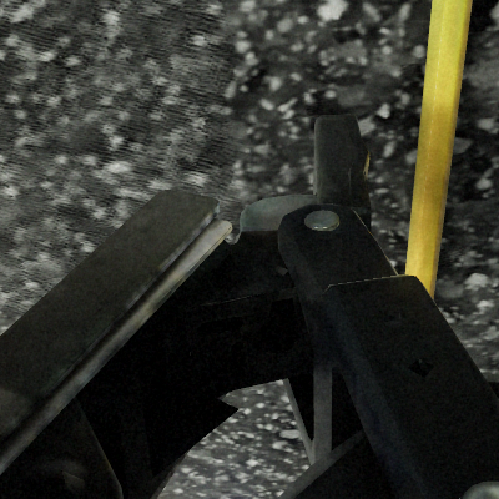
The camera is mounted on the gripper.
Q1. quick check: the spot at 11,283 left or right of the tool tip
A1. left

Q2. How far forward must the end effector still travel before its fingertips come level with the pencil in millimeters?
A2. 23 mm

Q3. How much lateral travel brings the tool tip in line with the spot at 139,146 in millimeters?
A3. 63 mm to the left

Q4. up or down, gripper frame, gripper line to the pencil, how far
Measure in millimeters.
A4. 14 mm down

Q5. In the wrist image, what vertical offset does the spot at 11,283 have from the end effector's pointing axis in millimeters?
A5. 51 mm down

